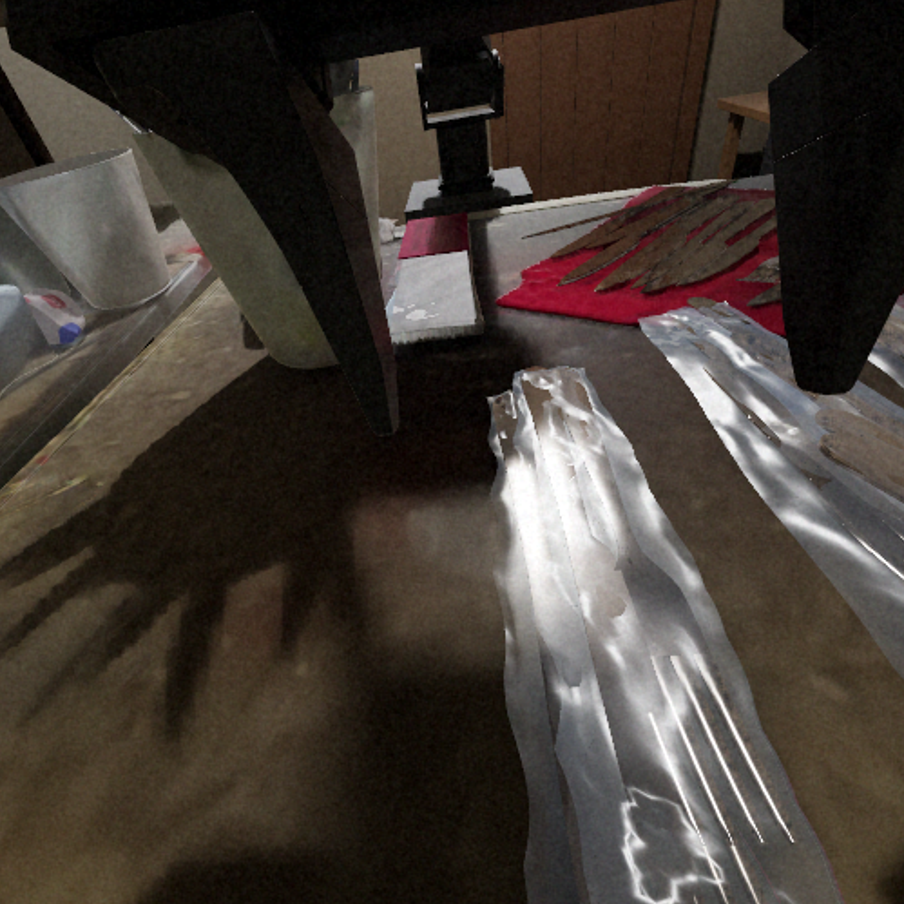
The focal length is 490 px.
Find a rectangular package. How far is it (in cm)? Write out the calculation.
Position in the image: (432, 281)
Opposite edges: (396, 293), (470, 285)
Span in the image = √((470 - 396)² + (293 - 285)²) = 74 px
Actual span ≈ 4.8 cm
Depth = focal length × actual span / span in the image = 490 × 4.8 / 74 = 31.8 cm
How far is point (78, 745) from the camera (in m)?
0.136
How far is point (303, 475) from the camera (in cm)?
21.2
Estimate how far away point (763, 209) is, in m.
0.360
